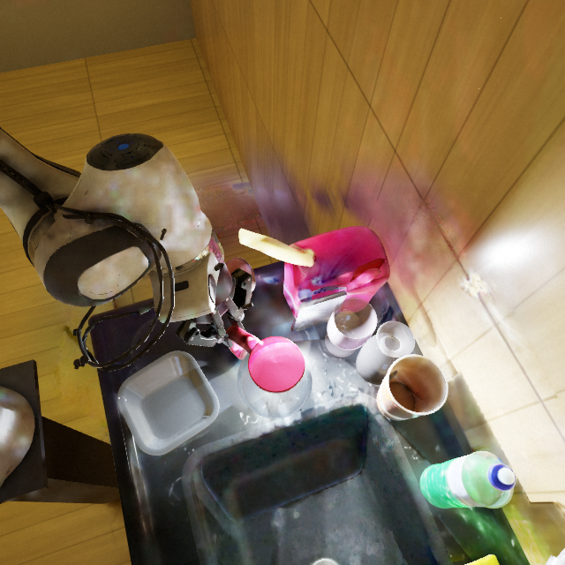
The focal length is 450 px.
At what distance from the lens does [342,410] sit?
733 millimetres

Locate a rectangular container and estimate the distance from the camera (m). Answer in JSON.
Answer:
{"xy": [172, 406], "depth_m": 0.710}

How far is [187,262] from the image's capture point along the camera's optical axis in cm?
49.5

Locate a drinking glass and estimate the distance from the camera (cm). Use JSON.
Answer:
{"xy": [360, 315], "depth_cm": 72.0}

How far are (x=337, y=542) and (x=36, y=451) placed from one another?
0.491m

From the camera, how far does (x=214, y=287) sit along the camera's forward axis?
1.691 feet

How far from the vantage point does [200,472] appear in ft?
2.267

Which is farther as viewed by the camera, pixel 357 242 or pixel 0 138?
pixel 357 242

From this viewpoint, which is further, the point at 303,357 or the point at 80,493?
the point at 80,493

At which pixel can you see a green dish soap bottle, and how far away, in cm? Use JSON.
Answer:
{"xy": [440, 490], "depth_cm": 58.8}

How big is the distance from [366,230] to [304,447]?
1.268ft

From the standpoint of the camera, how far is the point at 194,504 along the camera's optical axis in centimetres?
65.3

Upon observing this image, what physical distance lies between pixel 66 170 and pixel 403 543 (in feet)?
2.341

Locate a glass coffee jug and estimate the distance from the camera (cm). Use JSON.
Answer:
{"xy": [267, 387], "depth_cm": 61.6}

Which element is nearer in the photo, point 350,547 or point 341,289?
point 341,289

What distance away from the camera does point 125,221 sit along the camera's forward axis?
0.401m

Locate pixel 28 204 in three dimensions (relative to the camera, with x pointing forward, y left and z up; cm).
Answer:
(45.6, 25.8, 7.9)

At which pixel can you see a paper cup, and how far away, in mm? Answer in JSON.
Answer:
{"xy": [418, 388], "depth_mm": 705}

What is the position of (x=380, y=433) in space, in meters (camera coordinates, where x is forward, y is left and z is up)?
(0.717, -0.157, -0.240)

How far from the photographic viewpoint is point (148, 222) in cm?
43.8

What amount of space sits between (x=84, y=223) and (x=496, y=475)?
0.496 m

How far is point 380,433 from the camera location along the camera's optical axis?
2.359 ft
